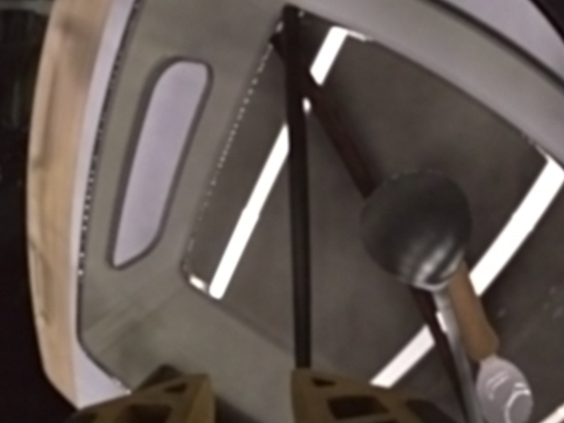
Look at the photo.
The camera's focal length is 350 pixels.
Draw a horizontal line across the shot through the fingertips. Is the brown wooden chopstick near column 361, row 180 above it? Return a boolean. True.
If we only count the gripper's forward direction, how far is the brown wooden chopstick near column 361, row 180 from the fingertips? Approx. 5 centimeters.
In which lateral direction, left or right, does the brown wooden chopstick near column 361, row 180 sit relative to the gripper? Right.
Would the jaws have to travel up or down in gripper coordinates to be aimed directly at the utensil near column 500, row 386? Down.
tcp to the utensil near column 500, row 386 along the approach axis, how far Approx. 2 centimeters.
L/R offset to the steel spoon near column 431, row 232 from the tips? 6 centimeters to the right.
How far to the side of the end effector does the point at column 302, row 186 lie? 2 centimeters to the right.
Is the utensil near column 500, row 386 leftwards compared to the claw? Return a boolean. False
